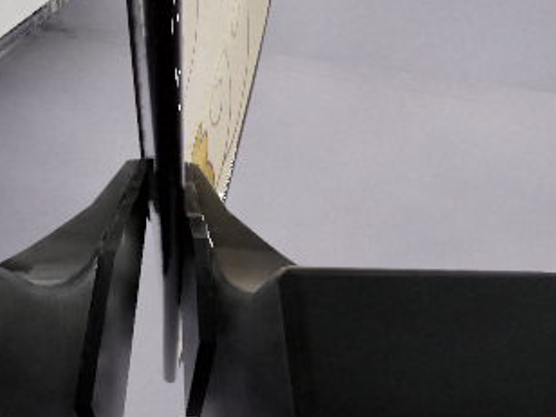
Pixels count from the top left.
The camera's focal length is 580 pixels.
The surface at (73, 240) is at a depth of 0.09 m.
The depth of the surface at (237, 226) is 0.10 m.
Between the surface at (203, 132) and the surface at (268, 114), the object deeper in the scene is the surface at (268, 114).
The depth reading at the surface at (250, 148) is 0.50 m.
